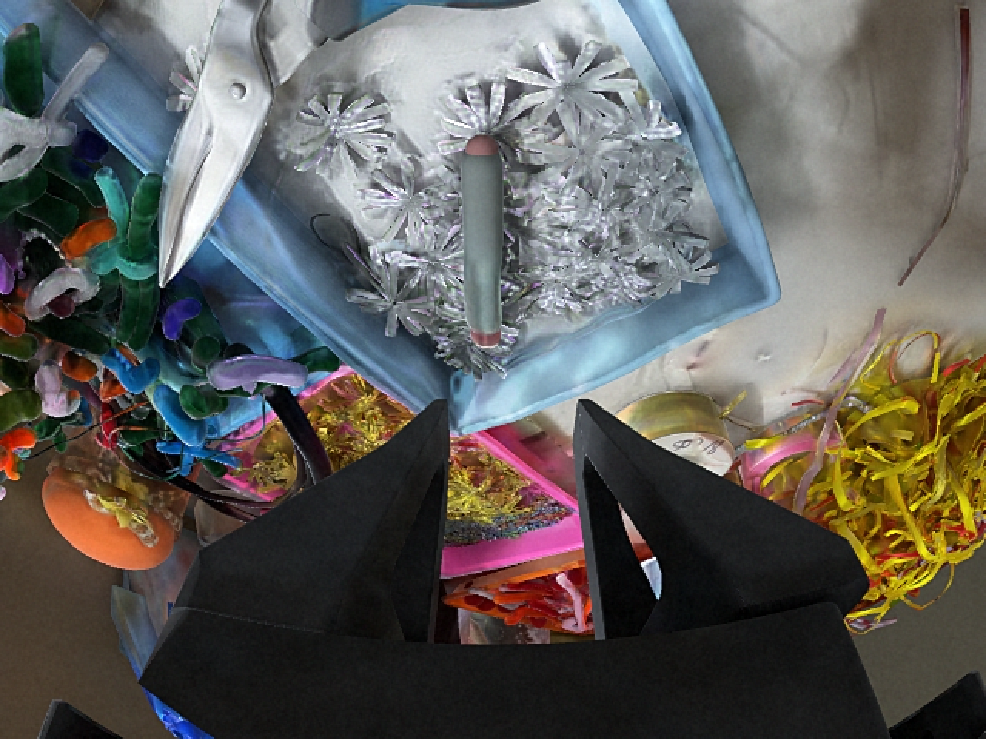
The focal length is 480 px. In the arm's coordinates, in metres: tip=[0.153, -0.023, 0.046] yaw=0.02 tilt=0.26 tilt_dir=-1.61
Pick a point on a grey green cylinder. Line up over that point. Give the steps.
Grey green cylinder: at (486, 296)
Going straight down, the gripper lands at: (509, 272)
Offset right in the image ≈ -0.008 m
Offset up in the image ≈ 0.002 m
Image right, in the arm's axes = (cos(yaw), sin(yaw)) = (cos(0.02), sin(0.02)) = (1.000, 0.020)
Image up, in the arm's axes = (-sin(yaw), cos(yaw)) = (-0.020, 1.000)
Move = offset right × image right + offset up × image up = -0.008 × (1.000, 0.020) + 0.002 × (-0.020, 1.000) = (-0.008, 0.002) m
New position = tip + move = (0.153, -0.023) + (-0.008, 0.002) = (0.145, -0.021) m
Distance to move = √((-0.008)² + 0.002²) = 0.008 m
Lined up before the move (within 0.02 m)? 0.008 < 0.02, so yes
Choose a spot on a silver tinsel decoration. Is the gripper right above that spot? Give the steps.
Silver tinsel decoration: at (543, 254)
Going straight down, the gripper lands at: (509, 272)
Offset right in the image ≈ 0.010 m
Offset up in the image ≈ 0.008 m
Image right, in the arm's axes = (cos(yaw), sin(yaw)) = (cos(0.02), sin(0.02)) = (1.000, 0.020)
Image up, in the arm's axes = (-sin(yaw), cos(yaw)) = (-0.020, 1.000)
Move = offset right × image right + offset up × image up = 0.010 × (1.000, 0.020) + 0.008 × (-0.020, 1.000) = (0.010, 0.008) m
New position = tip + move = (0.153, -0.023) + (0.010, 0.008) = (0.163, -0.015) m
Distance to move = √(0.010² + 0.008²) = 0.013 m
Lined up (within 0.02 m)? 0.013 < 0.02, so yes
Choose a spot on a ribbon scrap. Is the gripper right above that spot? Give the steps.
Ribbon scrap: at (960, 154)
Going straight down, the gripper lands at: (509, 272)
Offset right in the image ≈ 0.186 m
Offset up in the image ≈ 0.072 m
Image right, in the arm's axes = (cos(yaw), sin(yaw)) = (cos(0.02), sin(0.02)) = (1.000, 0.020)
Image up, in the arm's axes = (-sin(yaw), cos(yaw)) = (-0.020, 1.000)
Move = offset right × image right + offset up × image up = 0.186 × (1.000, 0.020) + 0.072 × (-0.020, 1.000) = (0.185, 0.076) m
New position = tip + move = (0.153, -0.023) + (0.185, 0.076) = (0.338, 0.053) m
Distance to move = √(0.185² + 0.076²) = 0.200 m
Lined up (within 0.02 m)? 0.200 ≥ 0.02, so no
